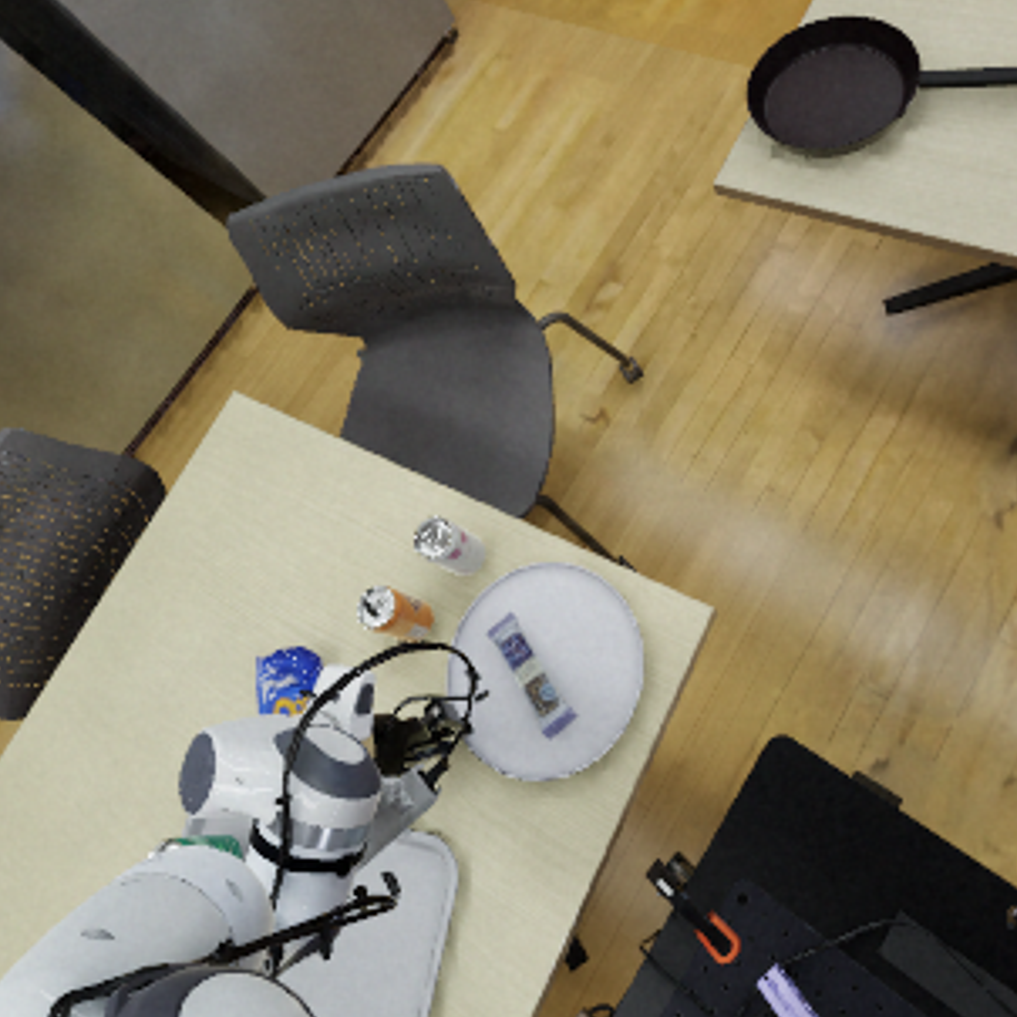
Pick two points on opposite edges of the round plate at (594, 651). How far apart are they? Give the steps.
True span ~ 26.5 cm
Edges: (547, 562), (547, 781)
Span in the image = 781 - 562 = 219 px
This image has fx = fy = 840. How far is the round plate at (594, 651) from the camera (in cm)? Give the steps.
Distance from the camera = focal length * true span / span in the image = 840 * 26.5 / 219 = 101.6 cm
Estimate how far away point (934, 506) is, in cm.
170.2
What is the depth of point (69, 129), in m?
1.895
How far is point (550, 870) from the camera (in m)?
0.971
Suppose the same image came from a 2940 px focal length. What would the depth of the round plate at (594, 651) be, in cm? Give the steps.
Distance from the camera = focal length * true span / span in the image = 2940 * 26.5 / 219 = 355.8 cm
